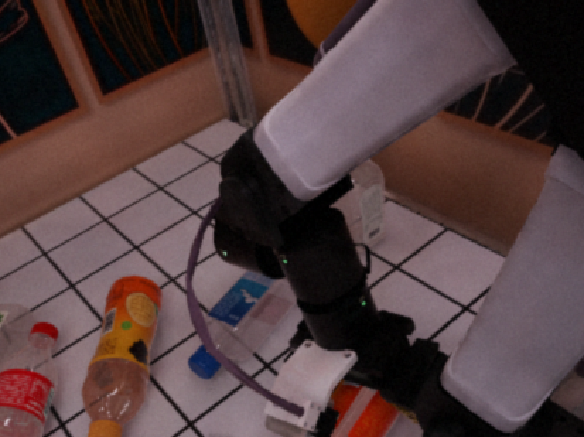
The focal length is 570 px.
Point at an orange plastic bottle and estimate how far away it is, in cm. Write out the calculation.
Pixel: (116, 348)
Edge pixels: (96, 347), (149, 360)
Apparent size = √((149 - 96)² + (360 - 347)²) = 55 px
Actual size ≈ 5.7 cm
Distance = focal length × actual size / apparent size = 570 × 5.7 / 55 = 59.1 cm
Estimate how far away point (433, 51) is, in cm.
22.5
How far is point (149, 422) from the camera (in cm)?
58.5
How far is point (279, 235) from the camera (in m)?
0.378
